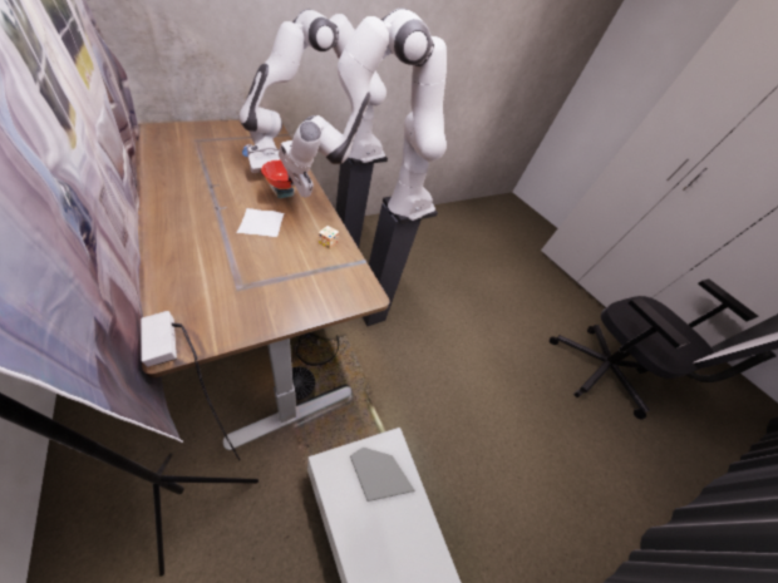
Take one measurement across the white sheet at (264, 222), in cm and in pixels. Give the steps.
Actual span ~ 14.6 cm
Opposite edges: (242, 220), (279, 224)
Apparent span = sqrt((279 - 242)**2 + (224 - 220)**2) = 37 px
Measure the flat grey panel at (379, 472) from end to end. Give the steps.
Actual span ~ 17.1 cm
Opposite edges: (359, 480), (398, 465)
Apparent span = sqrt((398 - 359)**2 + (480 - 465)**2) = 42 px
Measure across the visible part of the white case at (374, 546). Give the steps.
Actual span ~ 40.7 cm
Opposite edges: (335, 562), (437, 522)
Apparent span = sqrt((437 - 335)**2 + (562 - 522)**2) = 110 px
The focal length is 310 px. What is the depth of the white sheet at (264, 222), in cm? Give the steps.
Depth = focal length * actual span / apparent span = 310 * 14.6 / 37 = 122.3 cm
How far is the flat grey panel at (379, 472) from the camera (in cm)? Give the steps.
Depth = focal length * actual span / apparent span = 310 * 17.1 / 42 = 126.2 cm
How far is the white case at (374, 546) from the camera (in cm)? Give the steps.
Depth = focal length * actual span / apparent span = 310 * 40.7 / 110 = 114.7 cm
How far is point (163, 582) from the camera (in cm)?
116.6
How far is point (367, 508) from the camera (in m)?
1.163
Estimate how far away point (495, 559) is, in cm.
134.4
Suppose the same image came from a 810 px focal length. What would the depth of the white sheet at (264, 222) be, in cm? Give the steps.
Depth = focal length * actual span / apparent span = 810 * 14.6 / 37 = 319.6 cm
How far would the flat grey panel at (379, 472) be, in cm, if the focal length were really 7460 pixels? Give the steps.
Depth = focal length * actual span / apparent span = 7460 * 17.1 / 42 = 3037.3 cm
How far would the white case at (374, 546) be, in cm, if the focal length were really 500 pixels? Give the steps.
Depth = focal length * actual span / apparent span = 500 * 40.7 / 110 = 185.0 cm
